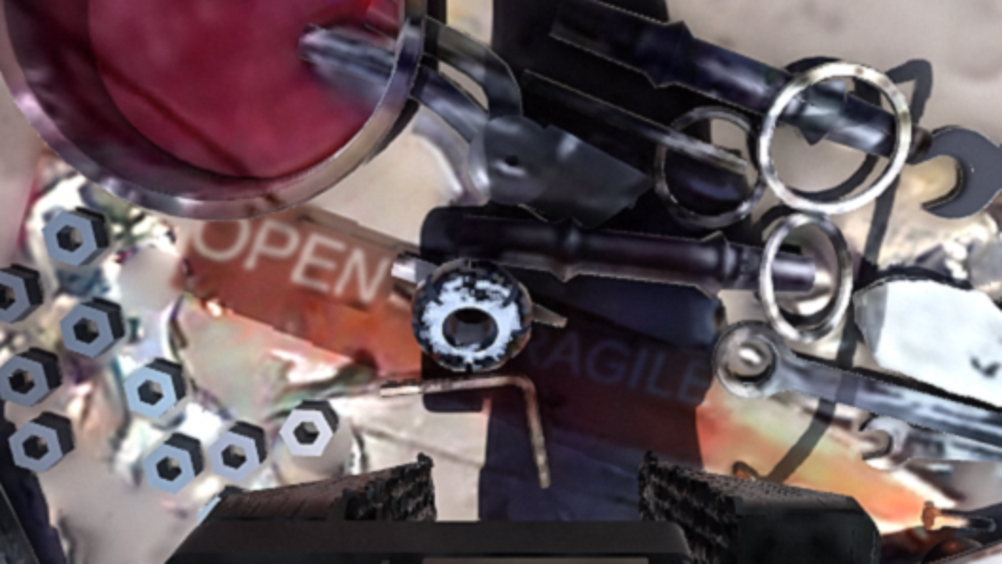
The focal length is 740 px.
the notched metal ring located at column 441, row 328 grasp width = 38 mm.
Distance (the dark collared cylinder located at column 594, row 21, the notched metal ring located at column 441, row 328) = 107 mm.
